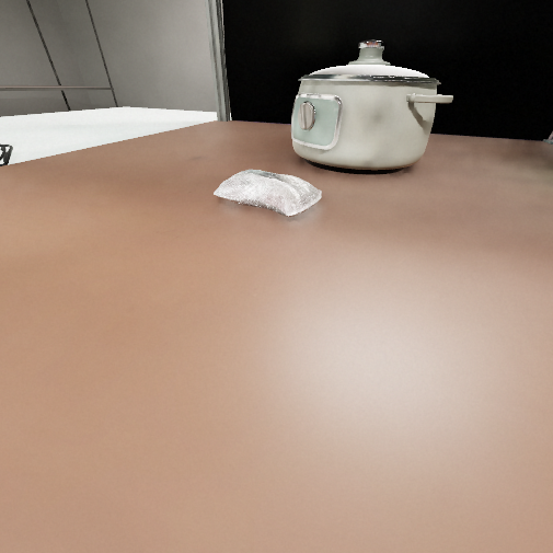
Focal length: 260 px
which one closer to camera, the silver sponge at (x=242, y=184) or the off-white pot at (x=367, y=137)?
the silver sponge
Compute the norm of the vector from the spot at pixel (x=281, y=548) to the silver sponge at (x=242, y=184). Roughly is fine.
0.29 m
What's the distance from my viewpoint to the spot at pixel (x=300, y=145)? Roughly is fine.
0.45 m
